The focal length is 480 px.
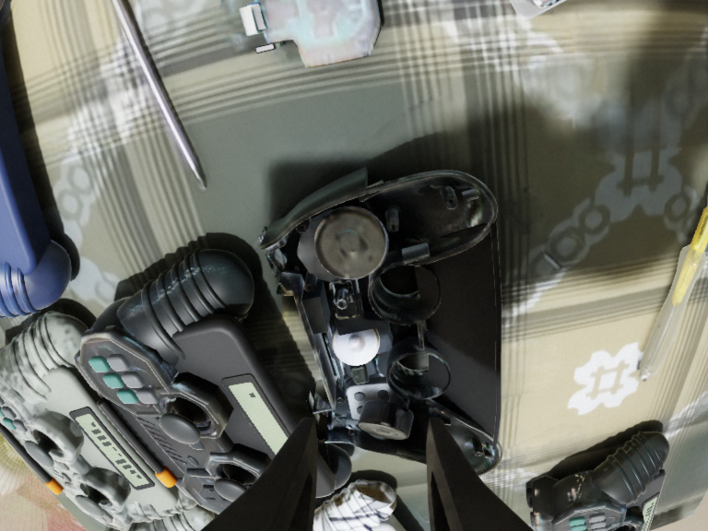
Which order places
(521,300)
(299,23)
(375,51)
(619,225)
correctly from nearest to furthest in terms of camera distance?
(299,23) → (375,51) → (619,225) → (521,300)

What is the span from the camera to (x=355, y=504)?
0.256 m

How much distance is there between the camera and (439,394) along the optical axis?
0.214 metres

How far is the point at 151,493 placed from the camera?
0.803 feet

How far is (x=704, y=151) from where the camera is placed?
167mm

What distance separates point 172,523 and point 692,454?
14.96 inches

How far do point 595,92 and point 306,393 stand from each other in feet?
0.641

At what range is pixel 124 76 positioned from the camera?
0.534ft

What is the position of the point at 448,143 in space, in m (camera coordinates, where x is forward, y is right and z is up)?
(0.174, 0.036, 0.046)

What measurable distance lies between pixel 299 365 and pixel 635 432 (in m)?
0.220

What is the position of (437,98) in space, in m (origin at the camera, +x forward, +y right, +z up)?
(0.166, 0.030, 0.062)

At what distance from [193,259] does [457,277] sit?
10.3 cm

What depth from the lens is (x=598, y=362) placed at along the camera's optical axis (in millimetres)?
228

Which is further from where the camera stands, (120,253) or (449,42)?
(120,253)

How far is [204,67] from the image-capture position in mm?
161

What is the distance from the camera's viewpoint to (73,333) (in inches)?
8.06

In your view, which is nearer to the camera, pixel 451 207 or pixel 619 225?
pixel 451 207
